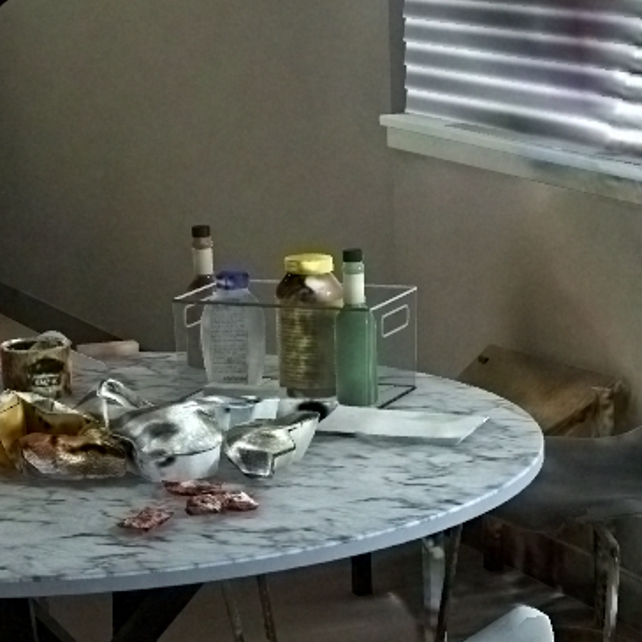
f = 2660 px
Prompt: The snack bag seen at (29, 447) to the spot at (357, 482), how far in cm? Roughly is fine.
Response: 35 centimetres

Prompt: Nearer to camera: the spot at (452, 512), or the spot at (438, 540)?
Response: the spot at (452, 512)

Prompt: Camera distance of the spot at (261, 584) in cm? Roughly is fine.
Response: 384 centimetres

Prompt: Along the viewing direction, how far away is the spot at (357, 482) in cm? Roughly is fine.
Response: 272 centimetres

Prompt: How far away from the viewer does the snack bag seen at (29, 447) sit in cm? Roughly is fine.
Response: 278 centimetres

